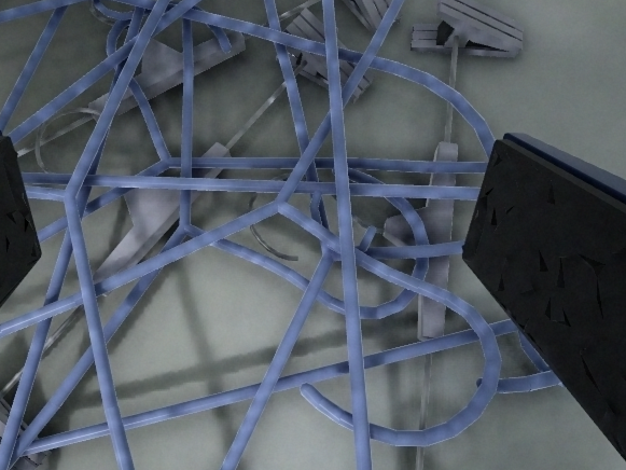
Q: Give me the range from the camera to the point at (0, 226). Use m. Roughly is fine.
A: Estimated at 0.07 m.
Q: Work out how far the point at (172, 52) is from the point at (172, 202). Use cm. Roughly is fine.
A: It comes to 10 cm.
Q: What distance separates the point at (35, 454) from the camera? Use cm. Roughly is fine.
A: Close to 18 cm.
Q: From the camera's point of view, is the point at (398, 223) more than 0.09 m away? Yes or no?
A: yes
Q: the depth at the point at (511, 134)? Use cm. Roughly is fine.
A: 9 cm or so.
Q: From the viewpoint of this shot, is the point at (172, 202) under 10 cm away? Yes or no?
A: no
